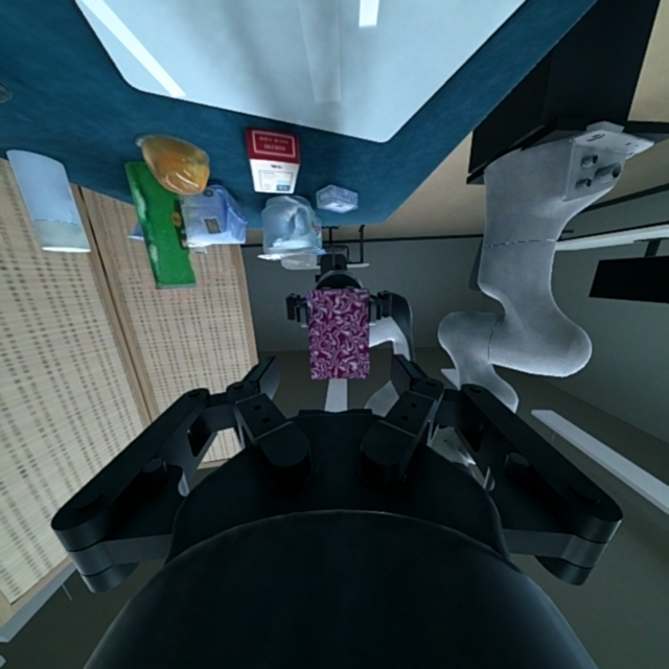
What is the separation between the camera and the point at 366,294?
18.3 centimetres

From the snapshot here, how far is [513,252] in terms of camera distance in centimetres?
37.0

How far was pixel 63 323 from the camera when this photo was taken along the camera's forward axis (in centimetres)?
69.9

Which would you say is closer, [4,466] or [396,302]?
[396,302]

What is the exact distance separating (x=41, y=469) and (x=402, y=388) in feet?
3.921

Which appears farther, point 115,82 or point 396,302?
point 396,302

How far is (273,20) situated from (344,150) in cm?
19.1

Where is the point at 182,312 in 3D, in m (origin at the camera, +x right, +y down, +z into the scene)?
(-0.653, -0.096, 0.886)

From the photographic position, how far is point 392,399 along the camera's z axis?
0.453m

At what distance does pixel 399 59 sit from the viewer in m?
0.187

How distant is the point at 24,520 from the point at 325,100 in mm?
1326

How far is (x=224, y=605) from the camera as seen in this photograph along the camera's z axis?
0.020 meters

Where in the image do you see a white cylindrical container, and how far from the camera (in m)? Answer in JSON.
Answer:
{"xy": [40, 197], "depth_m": 0.314}

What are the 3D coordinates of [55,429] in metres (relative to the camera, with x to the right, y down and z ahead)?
(-0.934, 0.317, 0.692)

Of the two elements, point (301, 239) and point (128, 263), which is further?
point (128, 263)

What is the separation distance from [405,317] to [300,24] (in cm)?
35.9

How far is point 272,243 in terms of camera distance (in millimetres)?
508

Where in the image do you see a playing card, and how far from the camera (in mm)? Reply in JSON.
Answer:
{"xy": [327, 350], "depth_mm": 200}

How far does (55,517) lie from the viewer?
4.9 centimetres
